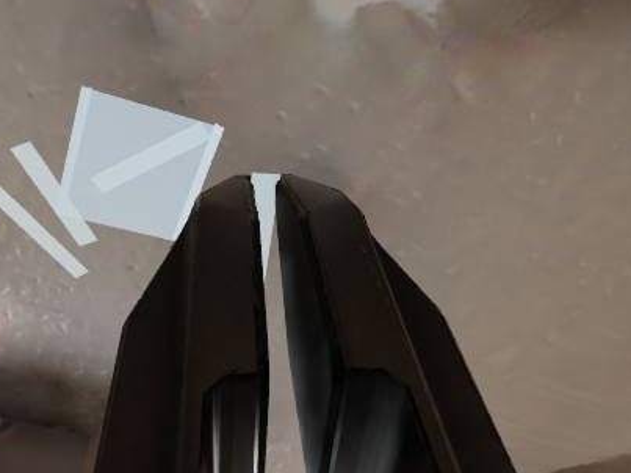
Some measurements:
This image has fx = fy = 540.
How long would a straight line from the insulator sheet at [143, 191] to the white strip at [19, 215] be, in cm? Reply in plain English. -> Measured in 3D, the distance from the insulator sheet at [143, 191] to the white strip at [19, 215] is 3.3 centimeters.
Say which is nearer to the lens: the insulator sheet at [143, 191] or the point at [60, 431]. Reply in plain English. -> The nearer to the camera, of the insulator sheet at [143, 191] and the point at [60, 431], is the insulator sheet at [143, 191].
I need the actual distance from the point at [176, 281] to the point at [60, 431], not the on-screen one. Measure in cm. Reply in plain English. -> The estimated distance from the point at [60, 431] to the point at [176, 281] is 15.5 centimeters.
What distance is the white strip at [19, 215] from the camera at, in cm? Reply in plain English. -> The white strip at [19, 215] lies at roughly 13.0 centimeters from the camera.
camera to the point at [324, 470] distance pls
Measure in cm. Reply in plain English. -> The estimated depth of the point at [324, 470] from the camera is 6.3 centimeters.
Estimate the true distance between the point at [310, 428] and the point at [384, 252]. Measure in cm. Reply in plain English. -> Measured point to point, the point at [310, 428] and the point at [384, 252] are 2.4 centimeters apart.
Kindly provide the distance between the point at [324, 470] and the point at [332, 274]. Measure in cm. Reply in plain English. -> A straight line from the point at [324, 470] to the point at [332, 274] would be 2.2 centimeters long.
Quick one: depth of the point at [176, 281], in cm? Reply in plain English. -> The depth of the point at [176, 281] is 6.7 centimeters.
